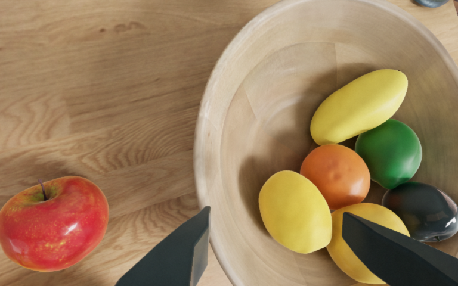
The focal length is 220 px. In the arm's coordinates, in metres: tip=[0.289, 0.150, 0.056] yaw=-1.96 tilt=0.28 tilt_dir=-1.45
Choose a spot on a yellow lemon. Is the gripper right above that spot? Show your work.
Yellow lemon: at (299, 215)
Spot straight below the gripper: (238, 202)
Offset right in the picture ≈ 0.047 m
Offset up in the picture ≈ -0.006 m
Picture right, in the arm's axes = (cos(yaw), sin(yaw)) = (cos(-1.96), sin(-1.96)) = (-0.379, -0.925)
Picture up, in the arm's axes = (-sin(yaw), cos(yaw)) = (0.925, -0.379)
Move = offset right * picture right + offset up * picture up = 0.047 * (-0.379, -0.925) + (-0.006) * (0.925, -0.379) = (-0.023, -0.041) m
New position = tip + move = (0.289, 0.150) + (-0.023, -0.041) = (0.266, 0.109) m
Distance to move = sqrt((-0.023)^2 + (-0.041)^2) = 0.047 m
Lined up (within 0.02 m)? 0.047 >= 0.02, so no
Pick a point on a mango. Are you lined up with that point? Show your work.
Mango: at (366, 93)
Spot straight below the gripper: (238, 202)
Offset right in the picture ≈ 0.139 m
Offset up in the picture ≈ 0.121 m
Picture right, in the arm's axes = (cos(yaw), sin(yaw)) = (cos(-1.96), sin(-1.96)) = (-0.379, -0.925)
Picture up, in the arm's axes = (-sin(yaw), cos(yaw)) = (0.925, -0.379)
Move = offset right * picture right + offset up * picture up = 0.139 * (-0.379, -0.925) + 0.121 * (0.925, -0.379) = (0.059, -0.174) m
New position = tip + move = (0.289, 0.150) + (0.059, -0.174) = (0.348, -0.024) m
Distance to move = sqrt(0.059^2 + (-0.174)^2) = 0.184 m
Lined up (within 0.02 m)? 0.184 >= 0.02, so no
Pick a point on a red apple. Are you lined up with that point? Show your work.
Red apple: at (67, 218)
Spot straight below the gripper: (238, 202)
Offset right in the picture ≈ -0.143 m
Offset up in the picture ≈ -0.008 m
Picture right, in the arm's axes = (cos(yaw), sin(yaw)) = (cos(-1.96), sin(-1.96)) = (-0.379, -0.925)
Picture up, in the arm's axes = (-sin(yaw), cos(yaw)) = (0.925, -0.379)
Move = offset right * picture right + offset up * picture up = -0.143 * (-0.379, -0.925) + (-0.008) * (0.925, -0.379) = (0.047, 0.135) m
New position = tip + move = (0.289, 0.150) + (0.047, 0.135) = (0.336, 0.285) m
Distance to move = sqrt(0.047^2 + 0.135^2) = 0.143 m
Lined up (within 0.02 m)? 0.143 >= 0.02, so no
